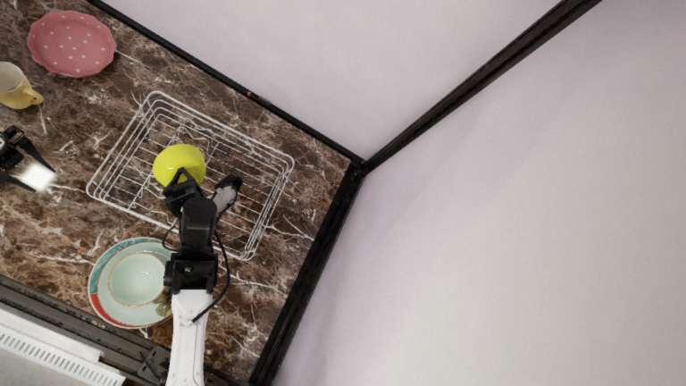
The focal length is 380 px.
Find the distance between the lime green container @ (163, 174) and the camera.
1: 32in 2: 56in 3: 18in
1: 32in
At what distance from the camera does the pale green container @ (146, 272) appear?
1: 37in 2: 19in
1: 37in
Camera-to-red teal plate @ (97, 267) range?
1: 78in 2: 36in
2: 36in
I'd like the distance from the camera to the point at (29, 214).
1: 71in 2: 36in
2: 36in
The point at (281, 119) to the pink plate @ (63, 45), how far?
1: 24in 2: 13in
1: 24in
